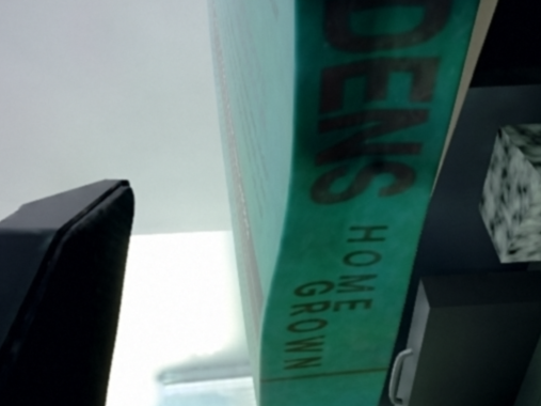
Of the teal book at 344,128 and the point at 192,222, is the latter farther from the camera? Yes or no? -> Yes
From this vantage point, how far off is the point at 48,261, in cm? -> I'd say 6.9 centimeters.
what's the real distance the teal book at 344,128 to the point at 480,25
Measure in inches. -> The distance is about 1.7 inches.
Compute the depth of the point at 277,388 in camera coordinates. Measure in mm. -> About 196 millimeters.
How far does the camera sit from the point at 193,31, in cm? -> It's about 148.5 centimeters away.
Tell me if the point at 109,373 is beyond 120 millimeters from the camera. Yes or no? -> No
